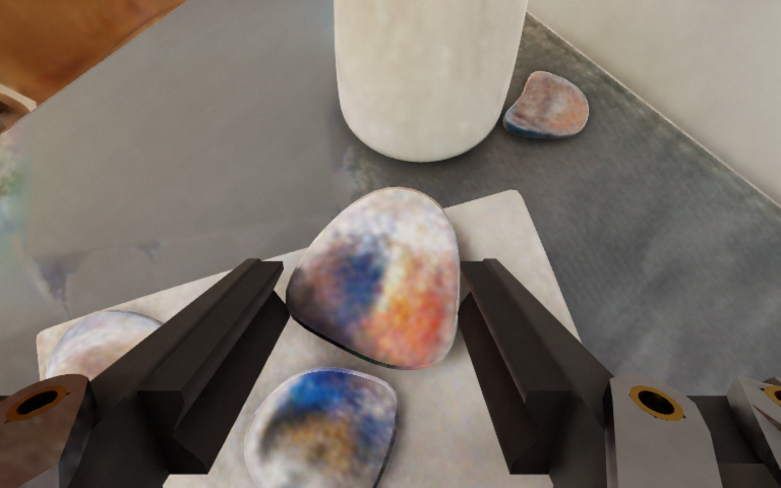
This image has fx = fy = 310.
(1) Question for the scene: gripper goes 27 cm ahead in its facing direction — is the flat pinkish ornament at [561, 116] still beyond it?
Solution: No.
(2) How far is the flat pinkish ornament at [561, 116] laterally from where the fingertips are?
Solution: The lateral move that lines the hand up with the flat pinkish ornament at [561, 116] is 136 mm right.
